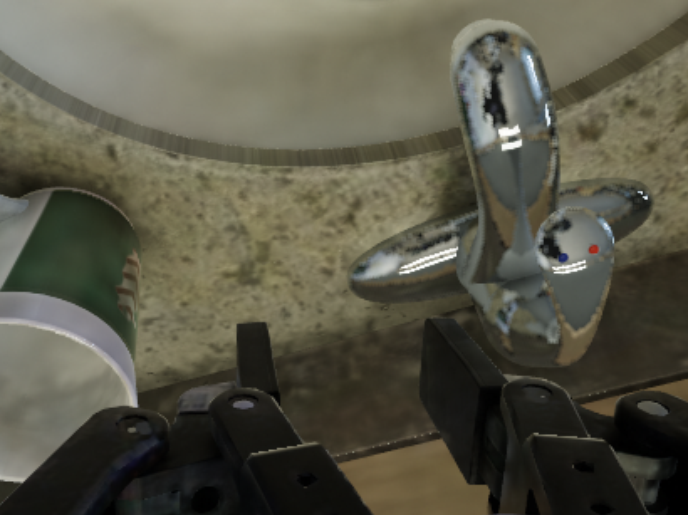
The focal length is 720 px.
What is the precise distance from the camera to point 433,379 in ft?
0.548

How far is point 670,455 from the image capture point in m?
0.123

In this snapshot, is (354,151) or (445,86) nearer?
(354,151)

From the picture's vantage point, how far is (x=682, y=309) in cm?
37.5

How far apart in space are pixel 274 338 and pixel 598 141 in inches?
7.75

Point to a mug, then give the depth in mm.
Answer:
[14,369], 323 mm

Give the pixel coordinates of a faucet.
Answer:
(463, 245)

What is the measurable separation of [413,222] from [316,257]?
53mm

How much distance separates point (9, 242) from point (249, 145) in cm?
12.5

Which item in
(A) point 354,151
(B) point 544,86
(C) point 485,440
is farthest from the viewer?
(A) point 354,151

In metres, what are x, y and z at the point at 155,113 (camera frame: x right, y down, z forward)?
(-0.094, -0.072, 0.348)

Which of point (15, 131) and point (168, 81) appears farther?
point (168, 81)

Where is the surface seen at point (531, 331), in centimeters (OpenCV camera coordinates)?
(7.6, 3.0, 30.4)

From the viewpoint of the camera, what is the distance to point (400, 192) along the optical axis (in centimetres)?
36.0

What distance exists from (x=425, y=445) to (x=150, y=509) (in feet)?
0.815

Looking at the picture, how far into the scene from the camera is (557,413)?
125 millimetres

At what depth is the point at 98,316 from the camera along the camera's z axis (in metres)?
0.267

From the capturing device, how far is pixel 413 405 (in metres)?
0.367

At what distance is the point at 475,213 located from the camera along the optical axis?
1.201 feet
